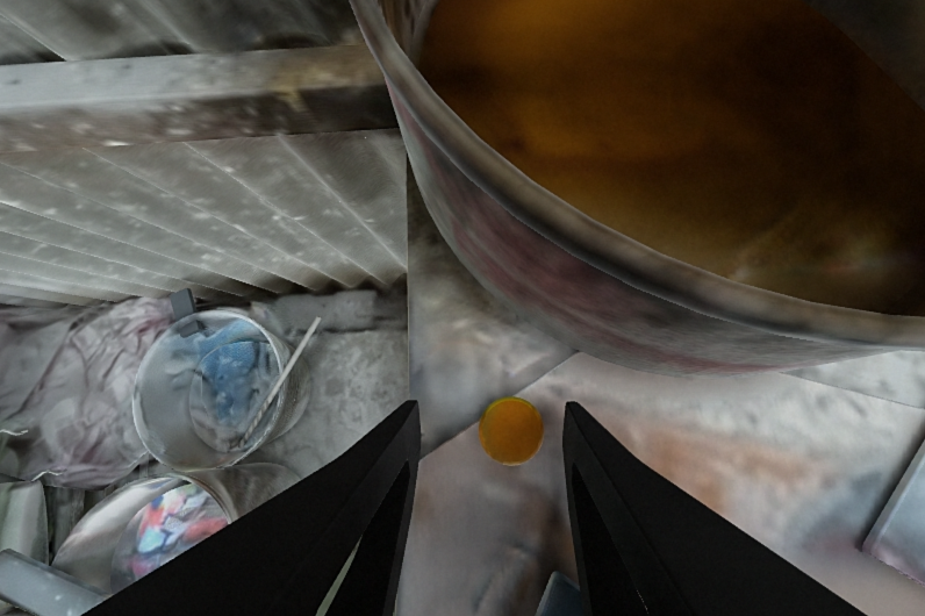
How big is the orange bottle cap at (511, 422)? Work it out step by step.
Actual span ≈ 1.8 cm
Endpoints: (511, 396), (511, 465)
Span in the image = 465 − 396 = 69 px
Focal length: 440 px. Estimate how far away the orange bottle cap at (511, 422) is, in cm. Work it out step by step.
Depth = focal length × actual span ÷ span in the image = 440 × 1.8 ÷ 69 = 11.5 cm
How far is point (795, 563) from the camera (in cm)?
11.3
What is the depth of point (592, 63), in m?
0.14
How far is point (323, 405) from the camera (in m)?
0.91
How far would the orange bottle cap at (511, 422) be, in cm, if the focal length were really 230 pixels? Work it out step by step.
Depth = focal length × actual span ÷ span in the image = 230 × 1.8 ÷ 69 = 6.0 cm
